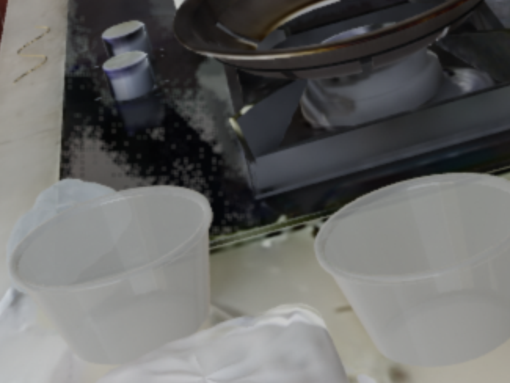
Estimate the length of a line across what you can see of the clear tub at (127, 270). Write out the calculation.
Actual size ≈ 11.2 cm
Edges: (40, 309), (208, 237)
Size in pixels = √((208 - 40)² + (309 - 237)²) = 183 px
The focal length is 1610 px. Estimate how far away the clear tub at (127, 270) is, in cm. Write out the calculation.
Distance = focal length · actual size / size in pixels = 1610 · 11.2 / 183 = 98.5 cm
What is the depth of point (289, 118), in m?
1.167
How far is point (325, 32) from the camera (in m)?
1.331
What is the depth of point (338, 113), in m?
1.202
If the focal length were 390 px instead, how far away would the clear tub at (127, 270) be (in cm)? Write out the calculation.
Distance = focal length · actual size / size in pixels = 390 · 11.2 / 183 = 23.9 cm
